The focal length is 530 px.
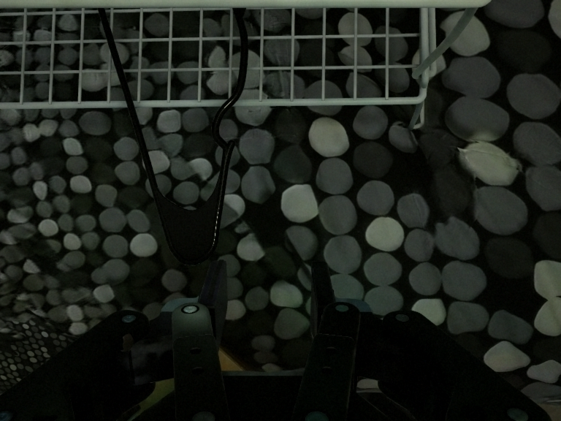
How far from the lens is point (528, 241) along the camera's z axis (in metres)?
0.57

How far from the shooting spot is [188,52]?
2.007ft

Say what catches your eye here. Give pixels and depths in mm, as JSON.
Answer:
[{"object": "white wire shelf rack", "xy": [327, 101], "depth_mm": 449}, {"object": "black hanger", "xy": [197, 242], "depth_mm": 441}]

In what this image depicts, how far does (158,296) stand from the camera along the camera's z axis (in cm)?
61.9

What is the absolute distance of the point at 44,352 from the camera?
67.5 cm

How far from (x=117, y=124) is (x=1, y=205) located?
0.568 feet

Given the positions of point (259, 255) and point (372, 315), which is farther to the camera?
point (259, 255)

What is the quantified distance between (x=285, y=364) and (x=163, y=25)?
436 mm

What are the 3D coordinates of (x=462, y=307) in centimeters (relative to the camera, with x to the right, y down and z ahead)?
(21.2, 11.3, 61.5)

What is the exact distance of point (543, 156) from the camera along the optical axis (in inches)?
22.62

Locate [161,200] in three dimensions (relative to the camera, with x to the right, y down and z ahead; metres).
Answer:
(-0.101, -0.008, 0.446)

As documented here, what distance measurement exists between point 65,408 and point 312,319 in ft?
0.32

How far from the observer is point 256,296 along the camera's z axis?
62.0cm

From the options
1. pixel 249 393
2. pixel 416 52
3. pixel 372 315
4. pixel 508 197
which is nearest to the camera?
pixel 249 393

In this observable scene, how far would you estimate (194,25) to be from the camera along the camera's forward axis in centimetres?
60.5

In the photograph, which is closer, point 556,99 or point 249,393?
point 249,393

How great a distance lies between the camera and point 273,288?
61.7cm

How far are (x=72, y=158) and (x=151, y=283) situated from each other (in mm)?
172
